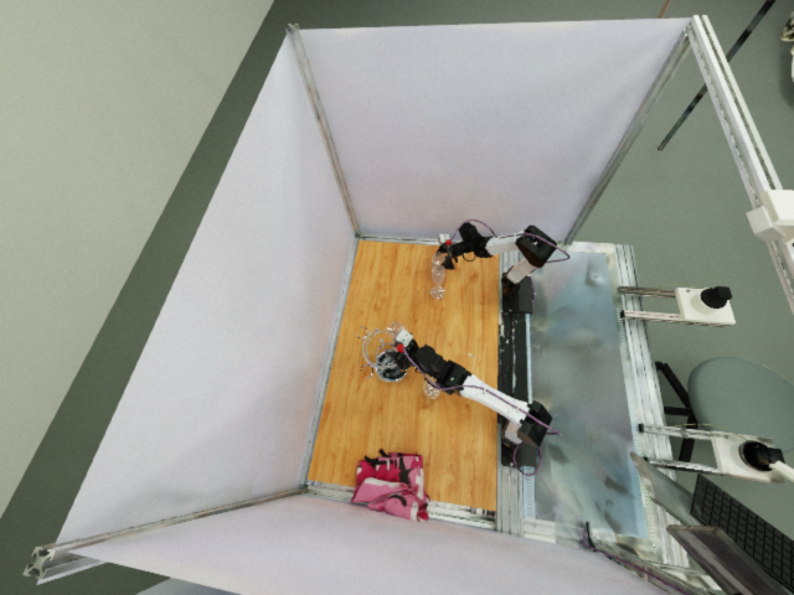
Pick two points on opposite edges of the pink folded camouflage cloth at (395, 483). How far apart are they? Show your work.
Real size ≈ 25.3 cm
Endpoints: (356, 477), (424, 488)
Apparent size = √((424 − 356)² + (488 − 477)²) = 69 px
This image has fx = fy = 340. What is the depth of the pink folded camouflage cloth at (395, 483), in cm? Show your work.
Depth = focal length × real size / apparent size = 340 × 25.3 / 69 = 124.7 cm
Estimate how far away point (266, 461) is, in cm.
101.3
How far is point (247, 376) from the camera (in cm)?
87.6
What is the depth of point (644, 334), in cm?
141.4
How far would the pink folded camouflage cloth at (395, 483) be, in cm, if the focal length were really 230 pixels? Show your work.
Depth = focal length × real size / apparent size = 230 × 25.3 / 69 = 84.3 cm
